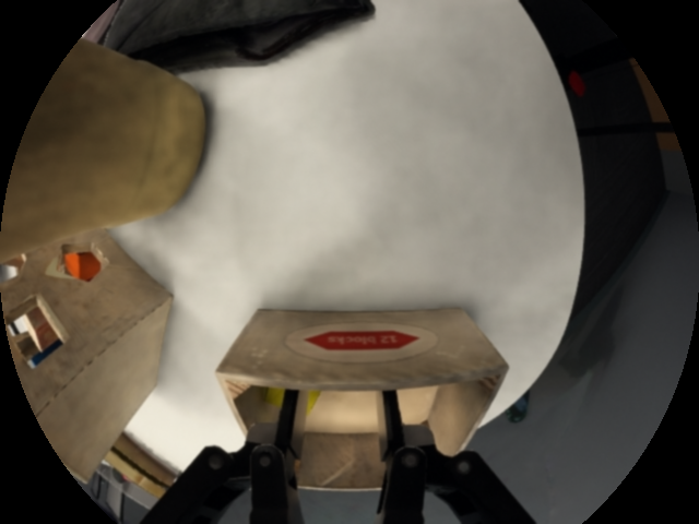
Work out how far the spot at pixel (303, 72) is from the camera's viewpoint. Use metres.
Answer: Looks like 0.101 m.
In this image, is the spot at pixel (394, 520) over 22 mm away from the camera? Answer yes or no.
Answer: Yes
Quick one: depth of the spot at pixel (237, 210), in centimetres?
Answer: Looks like 12.4 cm.
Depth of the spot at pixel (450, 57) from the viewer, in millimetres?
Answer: Roughly 96 mm.
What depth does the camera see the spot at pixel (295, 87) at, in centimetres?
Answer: Roughly 10.4 cm.
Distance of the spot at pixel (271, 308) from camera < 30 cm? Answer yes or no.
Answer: Yes
